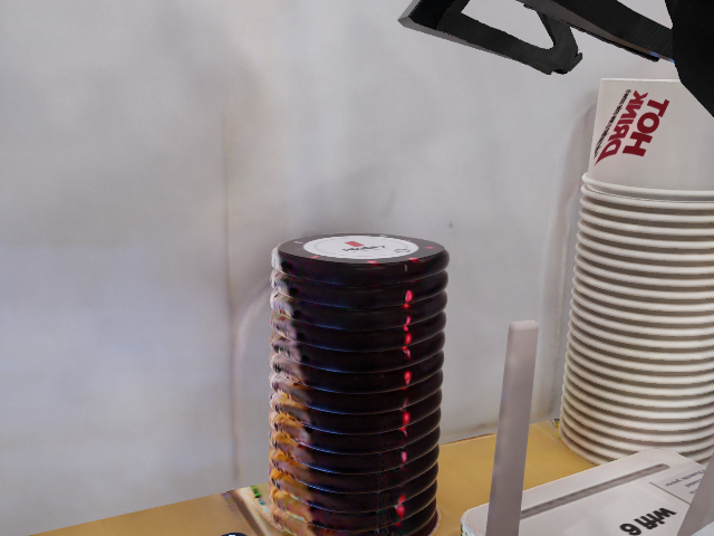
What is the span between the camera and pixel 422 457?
0.497m

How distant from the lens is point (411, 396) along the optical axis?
469 mm

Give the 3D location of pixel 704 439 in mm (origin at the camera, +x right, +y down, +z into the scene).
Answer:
(263, 130, 588)

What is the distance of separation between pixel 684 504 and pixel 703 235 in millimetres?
182

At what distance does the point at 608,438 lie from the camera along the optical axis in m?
0.594

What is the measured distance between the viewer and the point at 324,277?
0.442 meters

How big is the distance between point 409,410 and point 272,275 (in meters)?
0.118

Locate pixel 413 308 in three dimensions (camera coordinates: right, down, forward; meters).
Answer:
(0.033, 0.024, 0.455)

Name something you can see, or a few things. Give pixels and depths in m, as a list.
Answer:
- stack black pagers [391, 266]: 0.439 m

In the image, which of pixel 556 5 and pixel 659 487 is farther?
pixel 659 487

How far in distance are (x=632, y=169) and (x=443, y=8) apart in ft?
0.847

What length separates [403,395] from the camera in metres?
0.465

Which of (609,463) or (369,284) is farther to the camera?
(609,463)

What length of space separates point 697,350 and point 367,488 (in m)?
0.269

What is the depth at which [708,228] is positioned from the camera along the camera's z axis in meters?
0.542

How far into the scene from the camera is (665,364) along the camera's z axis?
0.565m

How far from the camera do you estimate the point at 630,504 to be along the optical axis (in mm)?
485

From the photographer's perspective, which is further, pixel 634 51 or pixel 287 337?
pixel 287 337
